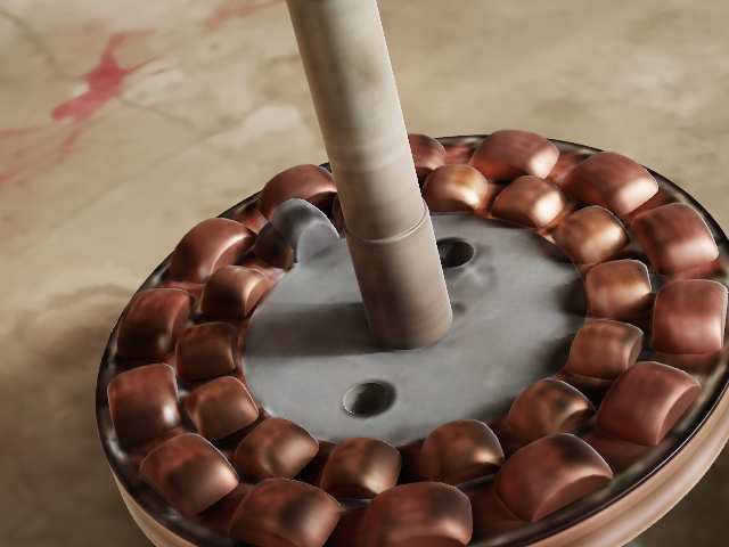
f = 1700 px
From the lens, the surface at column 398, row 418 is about 32cm away.
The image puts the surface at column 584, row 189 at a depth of 36cm.
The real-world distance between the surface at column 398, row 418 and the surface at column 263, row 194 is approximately 8cm.
